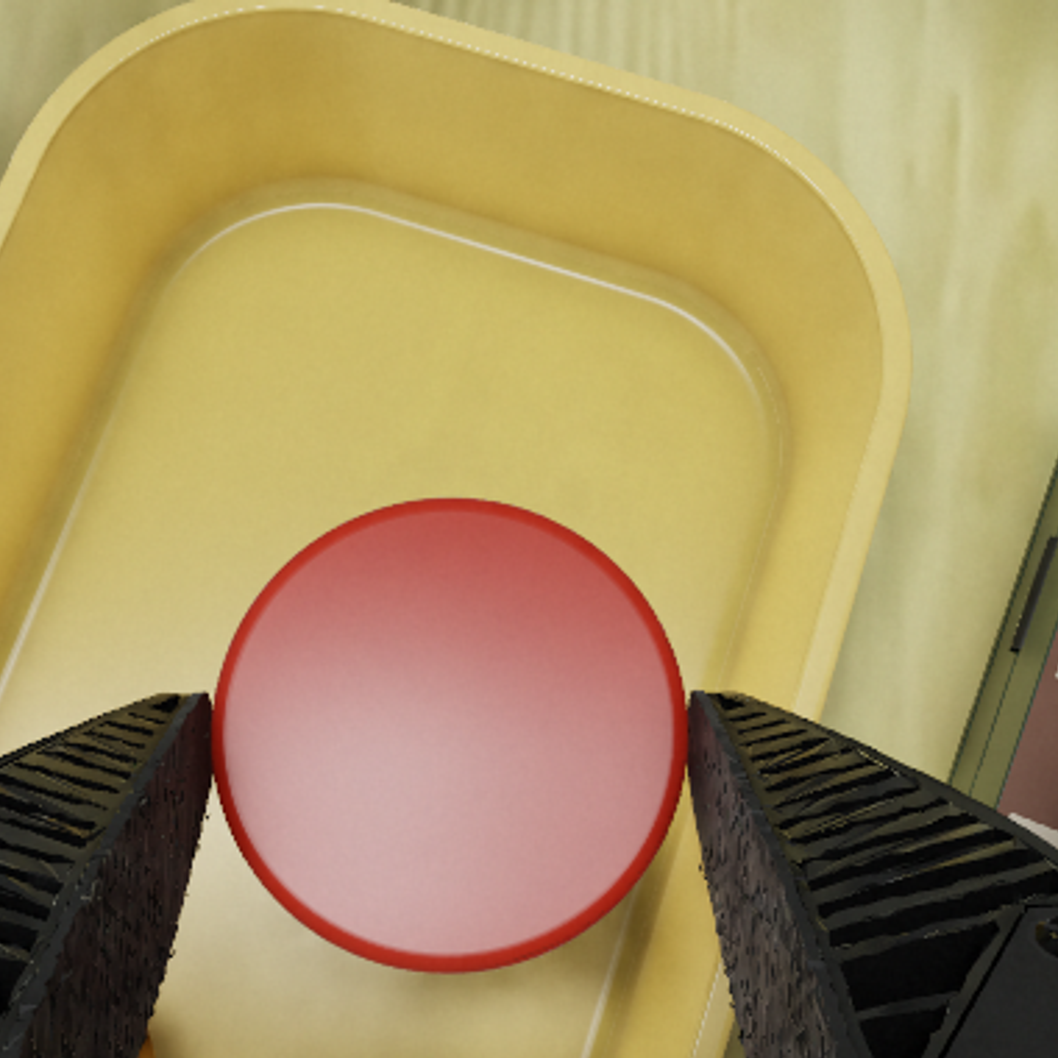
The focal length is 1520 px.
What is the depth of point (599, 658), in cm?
17.3
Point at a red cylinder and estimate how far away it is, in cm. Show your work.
Position in the image: (513, 753)
Endpoints: (211, 736), (687, 736)
Apparent size = 687 - 211 = 476 px
True size ≈ 5.3 cm
Depth = focal length * true size / apparent size = 1520 * 5.3 / 476 = 16.9 cm
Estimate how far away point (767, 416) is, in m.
0.320
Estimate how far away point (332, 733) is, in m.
0.171
